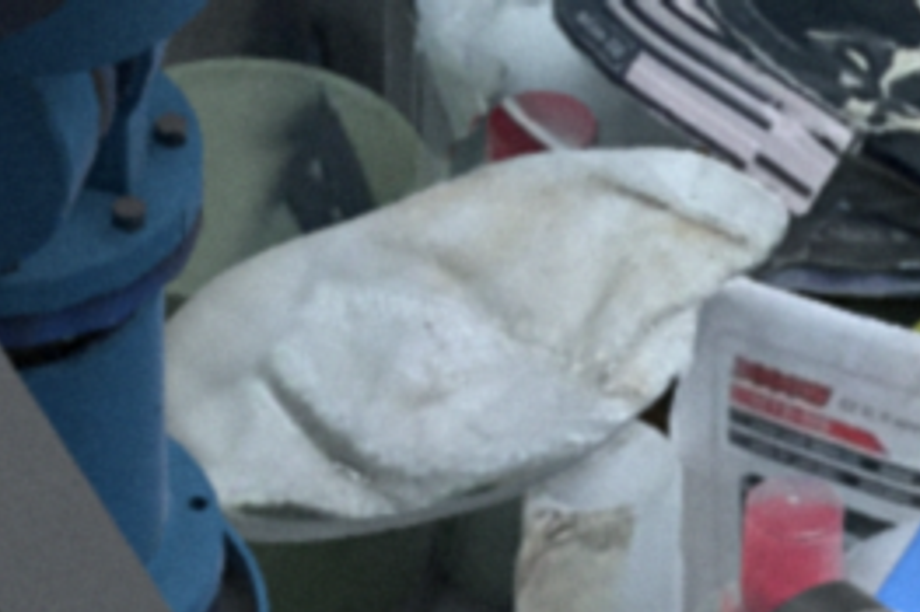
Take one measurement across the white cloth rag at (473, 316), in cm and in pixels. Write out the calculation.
Physical size ≈ 11.5 cm
Endpoints: (426, 193), (537, 481)
Size in pixels = √((537 - 426)² + (481 - 193)²) = 309 px
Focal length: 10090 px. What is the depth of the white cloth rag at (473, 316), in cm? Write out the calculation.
Depth = focal length × physical size / size in pixels = 10090 × 11.5 / 309 = 375.5 cm
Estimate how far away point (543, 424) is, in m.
3.716
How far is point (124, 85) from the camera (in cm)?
290.5
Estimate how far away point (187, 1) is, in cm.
277.9
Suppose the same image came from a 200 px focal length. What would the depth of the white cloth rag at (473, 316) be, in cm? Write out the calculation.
Depth = focal length × physical size / size in pixels = 200 × 11.5 / 309 = 7.4 cm
